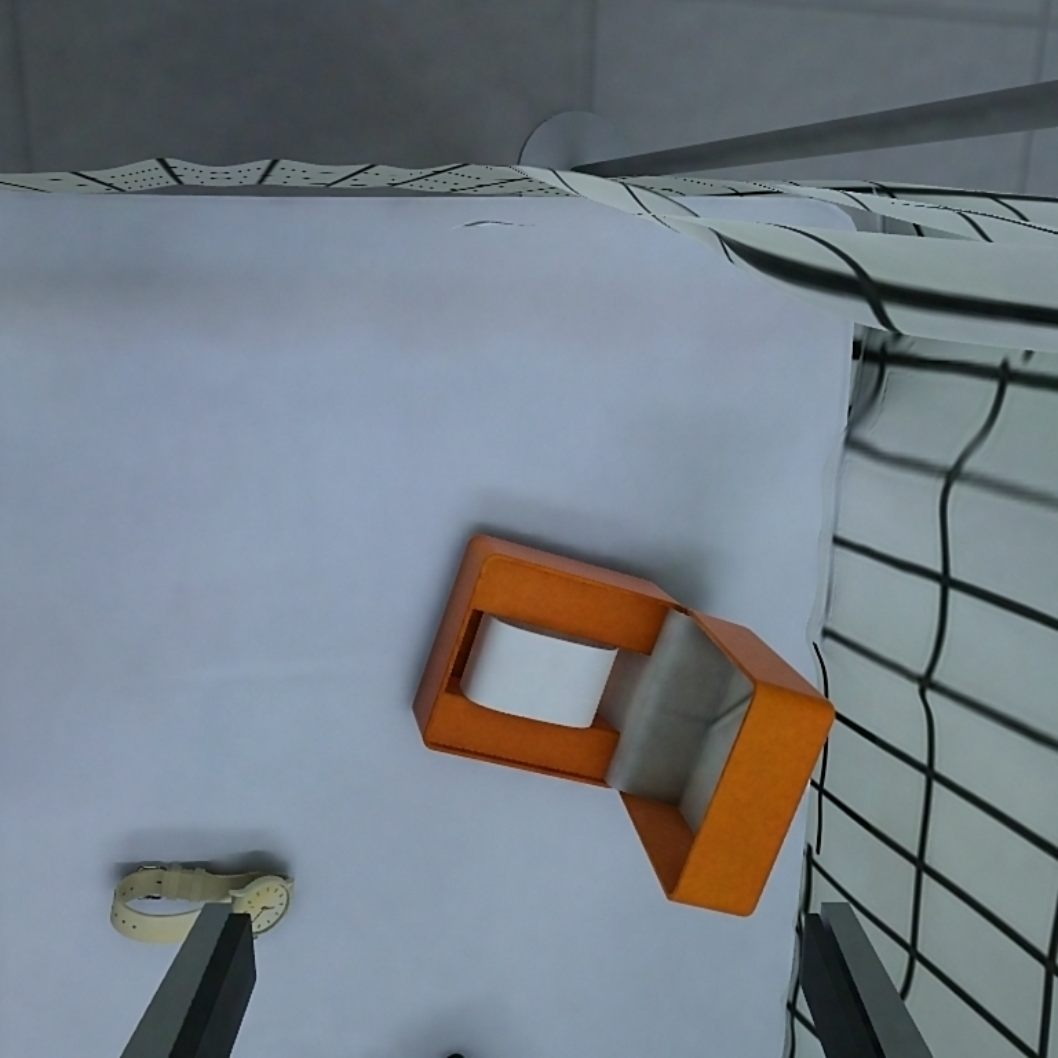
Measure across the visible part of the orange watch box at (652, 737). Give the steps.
Physical span ≈ 18.6 cm
Edge pixels: (432, 645), (800, 800)
Apparent span = √((800 - 432)² + (800 - 645)²) = 399 px
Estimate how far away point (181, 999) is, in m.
0.14
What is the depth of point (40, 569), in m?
0.48
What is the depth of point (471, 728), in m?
0.52
